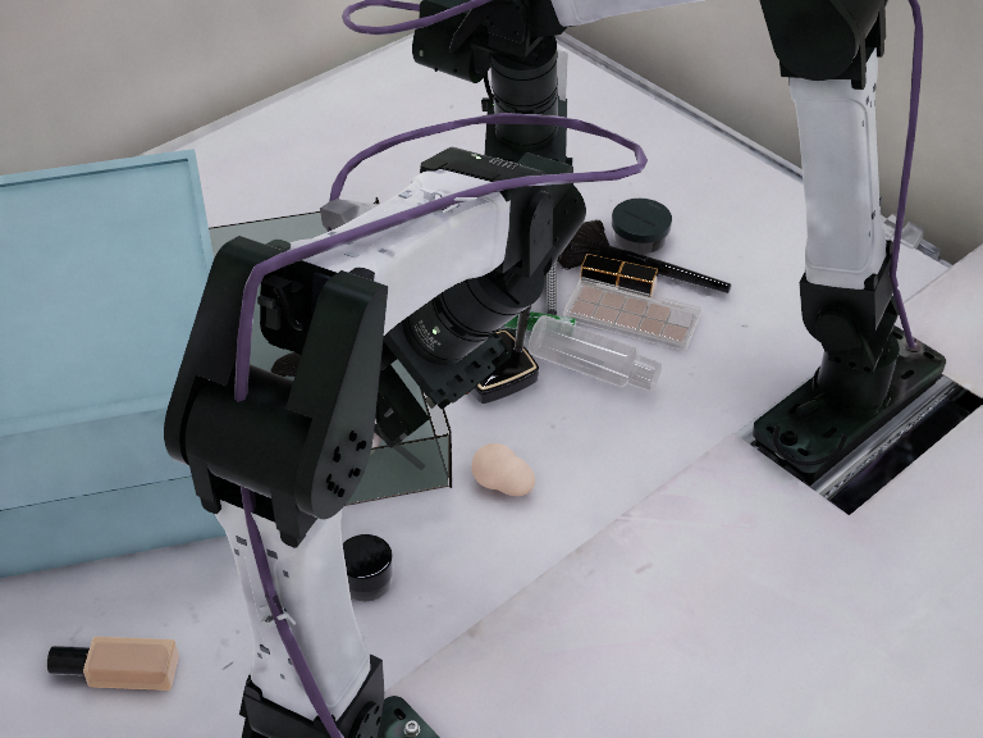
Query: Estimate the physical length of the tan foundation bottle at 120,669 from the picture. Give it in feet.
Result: Approximately 0.2 ft
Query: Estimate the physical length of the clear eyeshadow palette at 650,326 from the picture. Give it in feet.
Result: Approximately 0.4 ft
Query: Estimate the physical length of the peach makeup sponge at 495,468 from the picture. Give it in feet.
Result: Approximately 0.2 ft
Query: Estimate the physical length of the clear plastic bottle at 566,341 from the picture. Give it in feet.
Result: Approximately 0.3 ft
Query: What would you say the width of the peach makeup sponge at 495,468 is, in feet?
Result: Approximately 0.1 ft
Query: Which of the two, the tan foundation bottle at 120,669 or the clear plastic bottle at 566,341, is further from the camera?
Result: The clear plastic bottle
